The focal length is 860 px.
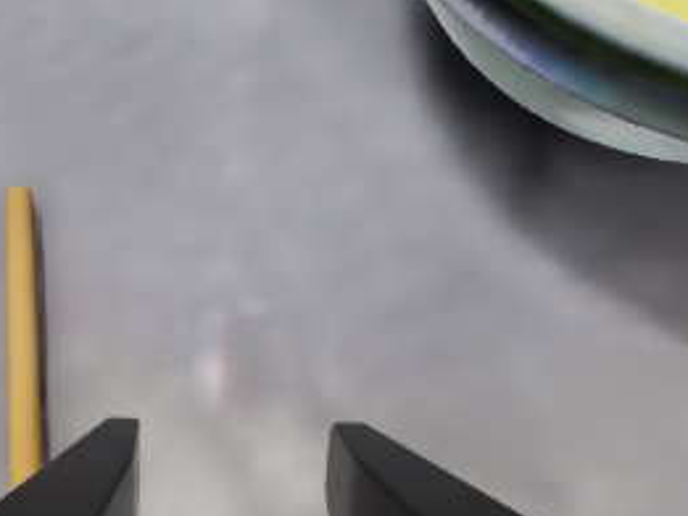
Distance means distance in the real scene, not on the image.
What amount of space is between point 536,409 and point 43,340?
0.11 m

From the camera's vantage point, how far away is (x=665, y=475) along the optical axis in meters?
0.20

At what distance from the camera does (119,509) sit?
81mm

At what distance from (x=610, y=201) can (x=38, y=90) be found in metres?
0.14

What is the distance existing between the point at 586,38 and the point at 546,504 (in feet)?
0.31

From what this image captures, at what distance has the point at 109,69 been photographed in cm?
21.8

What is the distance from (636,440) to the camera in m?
0.20

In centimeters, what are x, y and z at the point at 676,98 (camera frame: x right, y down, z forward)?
(5.8, -2.8, 17.3)

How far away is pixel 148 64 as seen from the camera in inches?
8.68

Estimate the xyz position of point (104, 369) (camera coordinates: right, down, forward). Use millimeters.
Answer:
(-54, 25, 184)

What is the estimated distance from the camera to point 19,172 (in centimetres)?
20.1

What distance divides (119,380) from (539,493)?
92mm

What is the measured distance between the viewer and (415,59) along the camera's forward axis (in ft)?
0.77

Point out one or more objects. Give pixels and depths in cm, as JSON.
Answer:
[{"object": "brown wooden chopstick", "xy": [22, 351], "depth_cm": 17.6}, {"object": "round bowl", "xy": [531, 82], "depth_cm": 19.5}]

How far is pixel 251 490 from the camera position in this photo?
178 millimetres
